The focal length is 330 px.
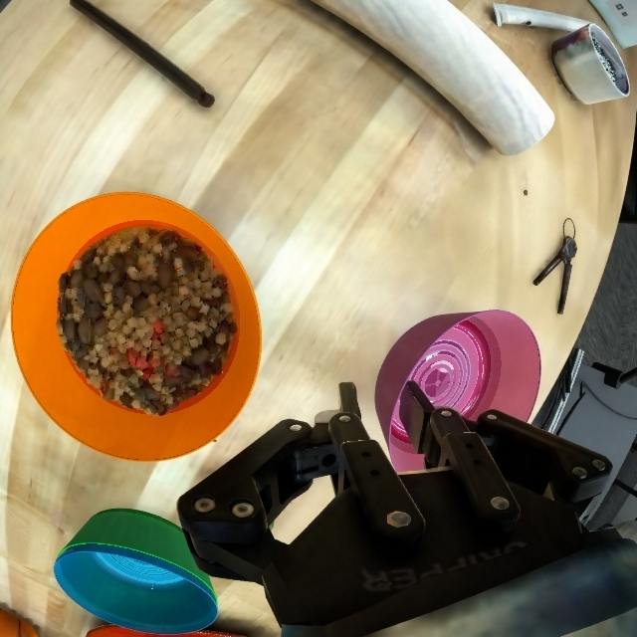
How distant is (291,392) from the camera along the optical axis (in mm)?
190

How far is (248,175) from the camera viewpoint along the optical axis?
15.8cm

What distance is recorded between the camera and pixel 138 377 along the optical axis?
0.491 feet

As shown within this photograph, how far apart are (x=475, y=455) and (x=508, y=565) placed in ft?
0.192

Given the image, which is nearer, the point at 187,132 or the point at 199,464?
the point at 187,132

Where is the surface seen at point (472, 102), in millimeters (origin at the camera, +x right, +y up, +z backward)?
(91, 129, -148)

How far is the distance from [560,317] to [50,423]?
0.415 meters

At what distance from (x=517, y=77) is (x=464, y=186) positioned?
0.277ft

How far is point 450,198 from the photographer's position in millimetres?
190

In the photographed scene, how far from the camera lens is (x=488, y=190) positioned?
19.6 cm

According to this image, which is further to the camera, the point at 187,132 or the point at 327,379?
the point at 327,379

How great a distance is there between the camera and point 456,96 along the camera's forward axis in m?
0.151

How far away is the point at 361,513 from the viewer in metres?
0.068

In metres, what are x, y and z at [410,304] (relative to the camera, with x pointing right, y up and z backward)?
(0.057, 0.009, -0.197)

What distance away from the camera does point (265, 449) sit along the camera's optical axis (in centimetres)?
9.7

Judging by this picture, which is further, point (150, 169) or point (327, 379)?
point (327, 379)

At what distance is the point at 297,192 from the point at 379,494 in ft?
0.490
